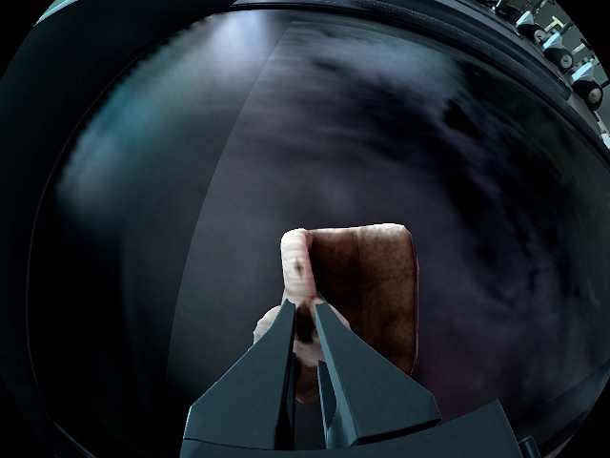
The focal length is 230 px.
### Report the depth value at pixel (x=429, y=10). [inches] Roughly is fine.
21 in

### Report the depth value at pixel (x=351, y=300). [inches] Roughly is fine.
4 in

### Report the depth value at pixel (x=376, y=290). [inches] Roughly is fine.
4 in

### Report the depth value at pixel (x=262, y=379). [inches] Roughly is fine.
2 in

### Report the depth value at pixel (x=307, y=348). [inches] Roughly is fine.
3 in

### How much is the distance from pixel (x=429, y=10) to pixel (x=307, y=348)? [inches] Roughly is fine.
45 in

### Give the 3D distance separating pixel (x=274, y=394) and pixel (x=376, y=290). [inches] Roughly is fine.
3 in

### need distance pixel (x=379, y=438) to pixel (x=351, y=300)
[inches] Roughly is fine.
3 in

